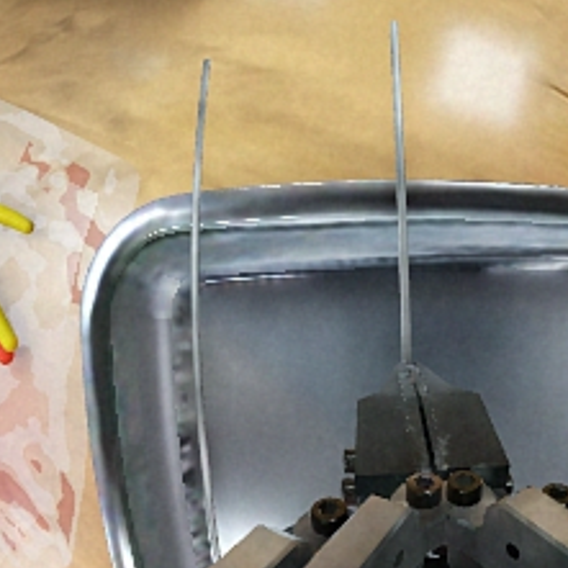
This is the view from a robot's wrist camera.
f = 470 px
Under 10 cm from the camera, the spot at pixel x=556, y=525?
yes
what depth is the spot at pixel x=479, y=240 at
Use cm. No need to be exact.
approximately 15 cm
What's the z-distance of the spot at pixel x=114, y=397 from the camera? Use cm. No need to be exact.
approximately 15 cm
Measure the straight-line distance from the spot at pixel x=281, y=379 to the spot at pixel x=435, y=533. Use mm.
approximately 132 mm
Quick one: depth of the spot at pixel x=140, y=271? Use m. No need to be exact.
approximately 0.17 m
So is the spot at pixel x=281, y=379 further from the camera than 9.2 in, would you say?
no
